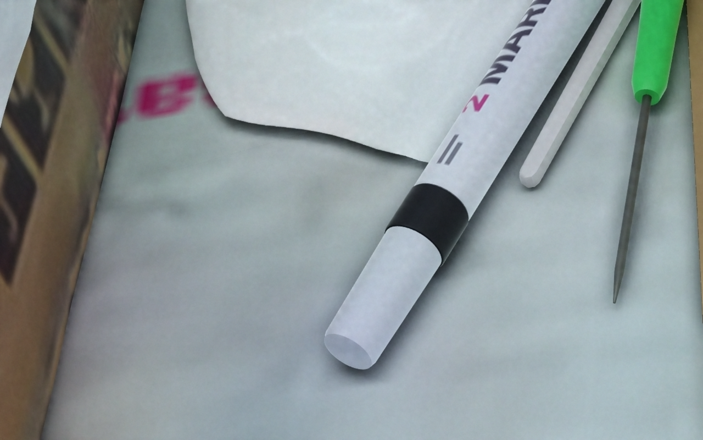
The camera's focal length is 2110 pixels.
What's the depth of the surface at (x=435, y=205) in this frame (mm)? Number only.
461

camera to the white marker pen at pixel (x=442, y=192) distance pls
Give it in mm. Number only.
463

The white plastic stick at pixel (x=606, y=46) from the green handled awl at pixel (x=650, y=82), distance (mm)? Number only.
22

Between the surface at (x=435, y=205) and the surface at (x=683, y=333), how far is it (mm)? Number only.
62

